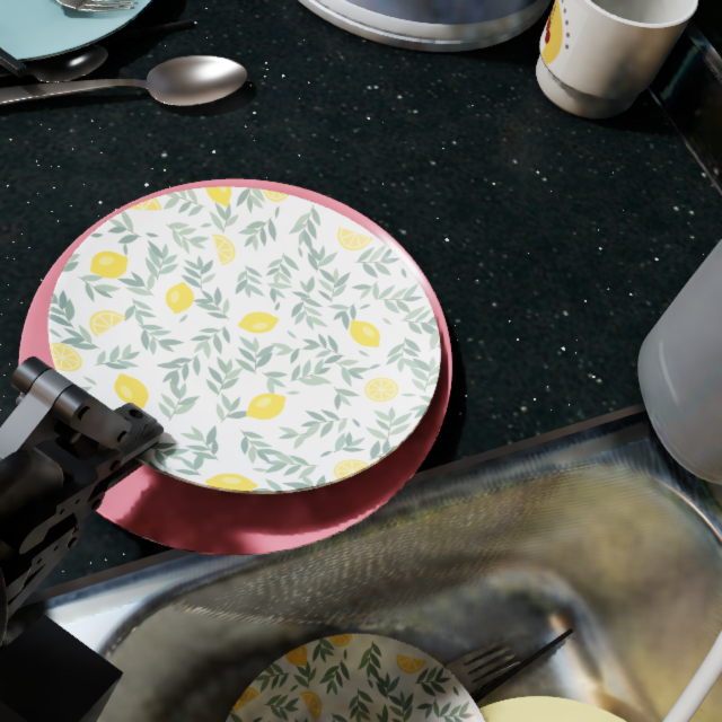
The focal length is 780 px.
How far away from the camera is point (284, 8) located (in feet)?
1.89

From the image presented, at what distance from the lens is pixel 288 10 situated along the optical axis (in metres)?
0.58

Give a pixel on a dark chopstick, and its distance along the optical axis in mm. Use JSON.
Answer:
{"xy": [570, 631], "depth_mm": 607}

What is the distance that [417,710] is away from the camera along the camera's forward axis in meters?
0.56

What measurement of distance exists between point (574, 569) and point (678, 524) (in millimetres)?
119

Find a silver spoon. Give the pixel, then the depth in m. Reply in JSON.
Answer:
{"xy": [196, 88], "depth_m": 0.524}

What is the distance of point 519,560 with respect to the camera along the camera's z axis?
23.47 inches

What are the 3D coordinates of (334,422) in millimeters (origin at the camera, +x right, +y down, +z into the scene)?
(-13, 31, 389)

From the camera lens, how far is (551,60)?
541mm

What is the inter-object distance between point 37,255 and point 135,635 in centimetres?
21.8

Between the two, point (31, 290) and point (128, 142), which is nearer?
point (31, 290)

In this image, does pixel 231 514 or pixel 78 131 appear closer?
pixel 231 514

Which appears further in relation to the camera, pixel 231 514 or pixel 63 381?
pixel 231 514

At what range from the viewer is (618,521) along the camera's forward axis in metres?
0.52

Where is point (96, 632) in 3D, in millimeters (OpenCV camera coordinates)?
(-131, 134, 387)

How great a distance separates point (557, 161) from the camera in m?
0.54

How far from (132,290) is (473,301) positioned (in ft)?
0.65

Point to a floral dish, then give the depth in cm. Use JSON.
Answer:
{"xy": [297, 295], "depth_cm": 43.7}

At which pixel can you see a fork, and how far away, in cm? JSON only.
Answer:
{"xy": [467, 680], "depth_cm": 58.9}

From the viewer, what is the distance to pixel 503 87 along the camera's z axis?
568mm

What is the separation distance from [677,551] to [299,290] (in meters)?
0.29
